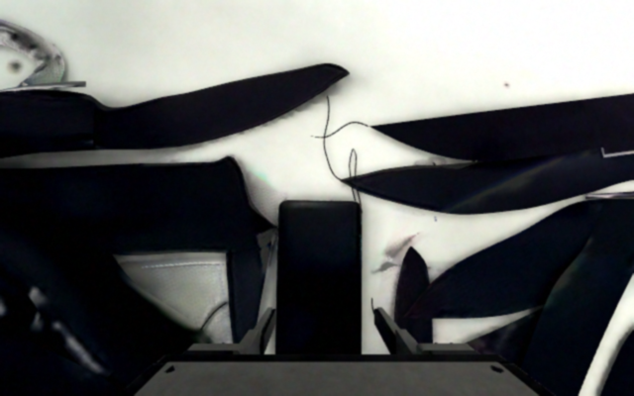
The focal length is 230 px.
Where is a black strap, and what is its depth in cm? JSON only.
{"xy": [601, 120], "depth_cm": 25.0}
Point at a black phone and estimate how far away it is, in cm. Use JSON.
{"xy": [304, 292], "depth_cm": 21.7}
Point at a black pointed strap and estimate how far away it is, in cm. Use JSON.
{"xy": [53, 115], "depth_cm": 19.6}
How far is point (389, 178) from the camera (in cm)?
23.7
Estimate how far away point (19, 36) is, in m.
0.23
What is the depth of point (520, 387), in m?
0.08
